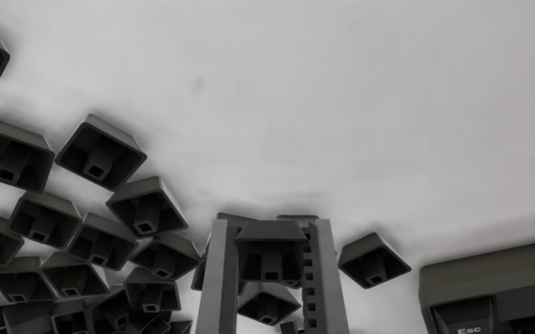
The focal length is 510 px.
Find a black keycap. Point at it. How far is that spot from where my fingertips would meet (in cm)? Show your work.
Where the fingertips would meet: at (271, 237), depth ≈ 13.4 cm
Black keycap: at (257, 239), depth ≈ 12.4 cm
Ahead = object depth - fingertip depth = 12.4 - 13.4 = -1.0 cm
Right of the fingertips ≈ -0.4 cm
Down from the fingertips ≈ -0.1 cm
Total distance = sqrt(ahead^2 + right^2 + down^2) = sqrt((-1.0)^2 + (-0.4)^2 + (-0.1)^2) = 1.1 cm
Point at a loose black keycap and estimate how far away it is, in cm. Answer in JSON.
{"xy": [92, 276], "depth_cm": 17.9}
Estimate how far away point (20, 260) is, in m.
0.172
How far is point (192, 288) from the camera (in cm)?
17.5
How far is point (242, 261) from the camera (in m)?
0.133
